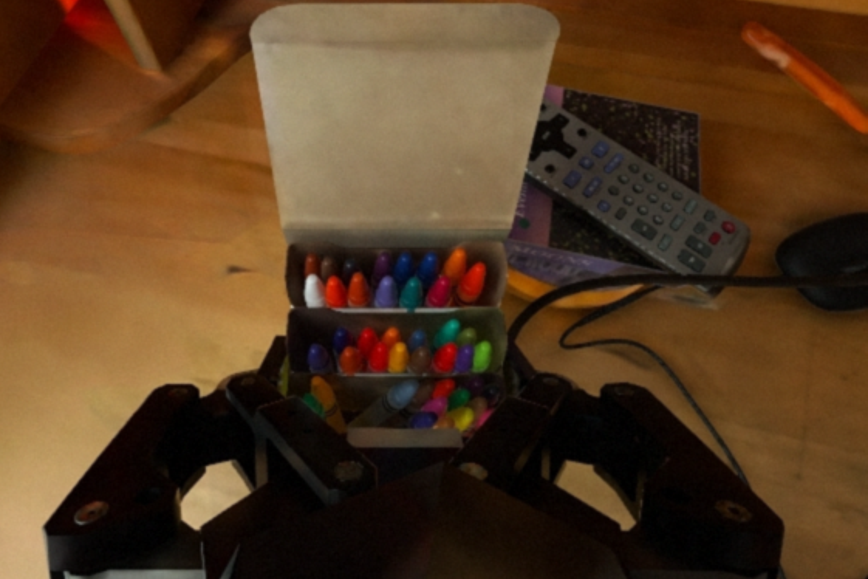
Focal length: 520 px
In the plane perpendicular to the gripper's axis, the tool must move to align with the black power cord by 8.3 in to the right and 0.8 in up.
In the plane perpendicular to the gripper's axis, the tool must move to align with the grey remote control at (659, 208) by 5.6 in to the right and 1.8 in up.
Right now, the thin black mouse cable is 7.2 in from the gripper tips.
